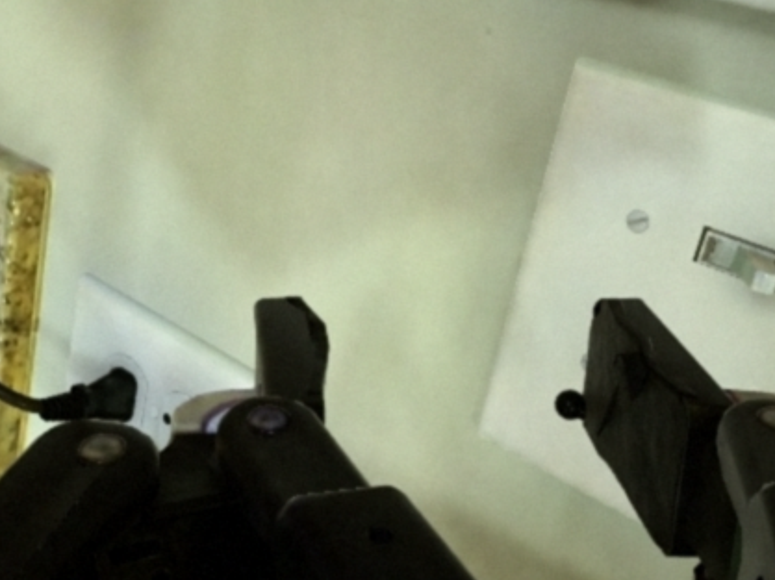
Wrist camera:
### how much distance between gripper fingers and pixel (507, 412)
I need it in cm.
18.2 centimeters

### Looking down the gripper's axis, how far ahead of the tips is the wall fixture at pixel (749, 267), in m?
0.101 meters

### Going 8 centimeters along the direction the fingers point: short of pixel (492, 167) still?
yes

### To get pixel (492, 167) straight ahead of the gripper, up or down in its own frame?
down

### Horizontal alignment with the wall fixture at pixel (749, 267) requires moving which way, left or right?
right

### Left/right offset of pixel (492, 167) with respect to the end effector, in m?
0.047 meters to the right

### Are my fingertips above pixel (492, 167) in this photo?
no

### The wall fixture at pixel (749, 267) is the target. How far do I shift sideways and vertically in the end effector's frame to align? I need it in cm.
9.7 centimeters to the right, 2.5 centimeters down

